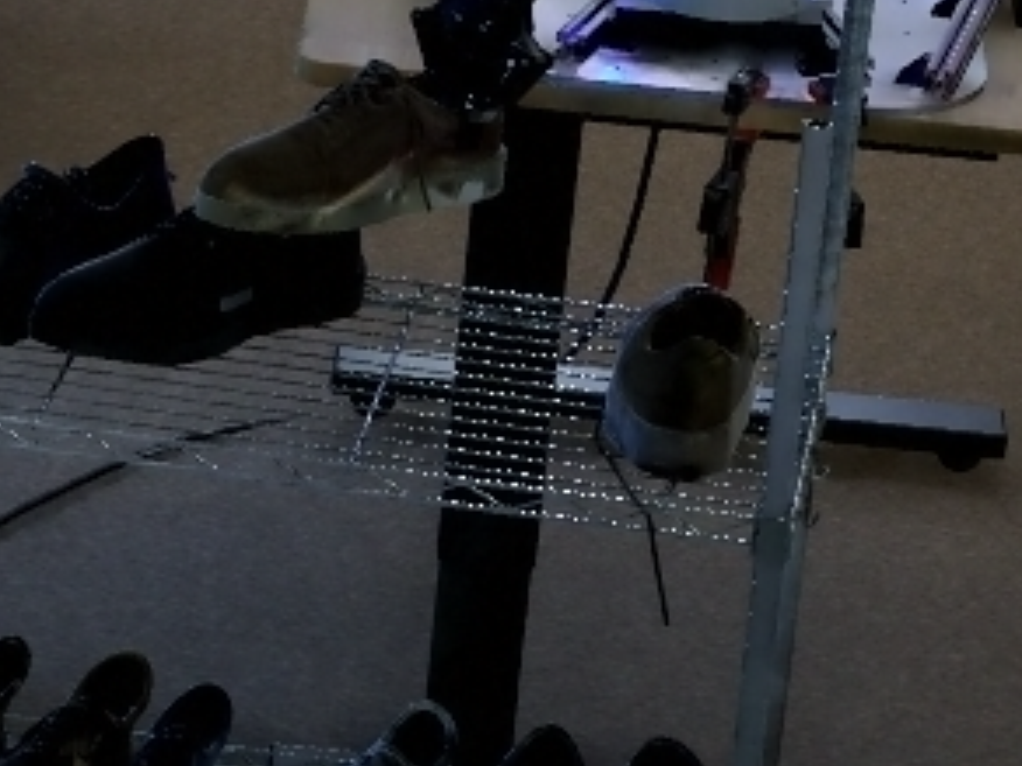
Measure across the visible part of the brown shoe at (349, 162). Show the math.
True size ≈ 10.7 cm
Opposite edges: (332, 89), (364, 226)
Size in the image = √((364 − 332)² + (226 − 89)²) = 141 px
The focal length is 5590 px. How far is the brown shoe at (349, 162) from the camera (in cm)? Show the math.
Depth = focal length × true size / size in the image = 5590 × 10.7 / 141 = 424.2 cm
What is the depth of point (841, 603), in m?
5.402
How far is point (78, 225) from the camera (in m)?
4.370
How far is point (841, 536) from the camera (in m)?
5.551
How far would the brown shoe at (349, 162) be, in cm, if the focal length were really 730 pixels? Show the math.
Depth = focal length × true size / size in the image = 730 × 10.7 / 141 = 55.4 cm
